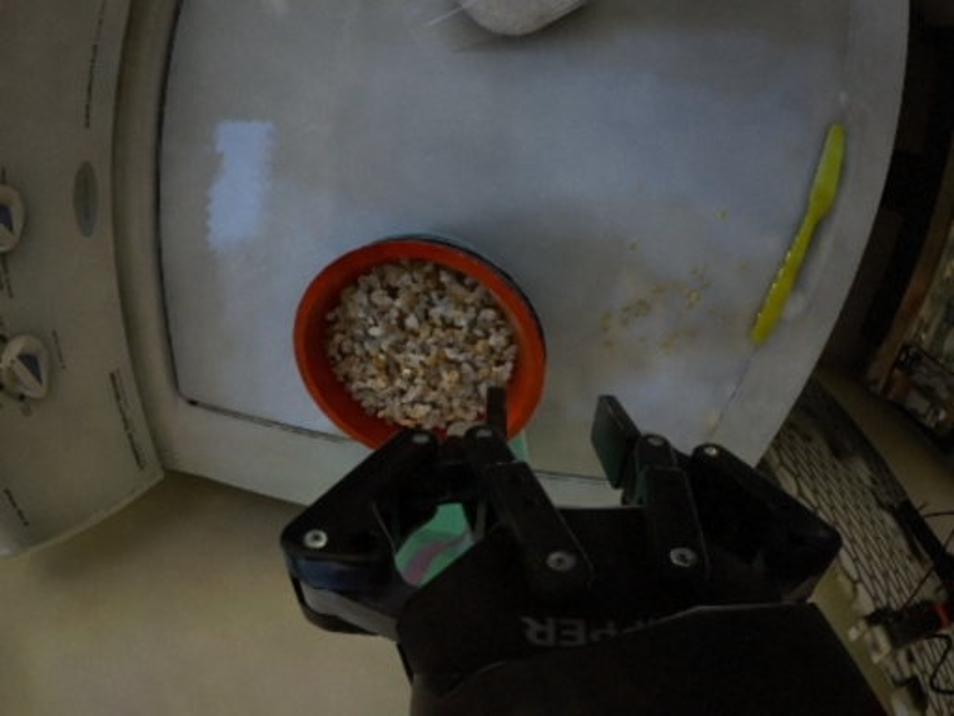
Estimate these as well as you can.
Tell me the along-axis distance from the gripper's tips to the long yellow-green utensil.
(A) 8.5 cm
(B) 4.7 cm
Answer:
A
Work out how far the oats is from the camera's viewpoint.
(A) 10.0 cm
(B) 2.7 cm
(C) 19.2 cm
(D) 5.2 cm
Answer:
C
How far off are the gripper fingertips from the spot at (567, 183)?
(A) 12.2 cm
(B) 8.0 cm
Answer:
A
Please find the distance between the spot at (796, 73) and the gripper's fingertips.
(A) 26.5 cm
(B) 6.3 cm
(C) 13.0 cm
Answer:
A
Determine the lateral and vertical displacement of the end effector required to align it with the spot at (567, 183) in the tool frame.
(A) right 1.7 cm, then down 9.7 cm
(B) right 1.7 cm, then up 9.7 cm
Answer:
B
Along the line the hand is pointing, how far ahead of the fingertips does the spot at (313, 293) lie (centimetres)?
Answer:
1.1 cm.
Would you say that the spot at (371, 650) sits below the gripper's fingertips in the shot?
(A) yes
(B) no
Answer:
A
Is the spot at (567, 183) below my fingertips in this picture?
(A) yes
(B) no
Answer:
B
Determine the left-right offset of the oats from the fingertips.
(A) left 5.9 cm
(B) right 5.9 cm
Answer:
A
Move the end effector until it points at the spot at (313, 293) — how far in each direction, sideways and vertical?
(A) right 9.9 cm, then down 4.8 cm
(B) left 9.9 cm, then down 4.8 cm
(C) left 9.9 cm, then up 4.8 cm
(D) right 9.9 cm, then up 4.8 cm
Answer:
C
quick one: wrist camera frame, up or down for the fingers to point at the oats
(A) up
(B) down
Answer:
A
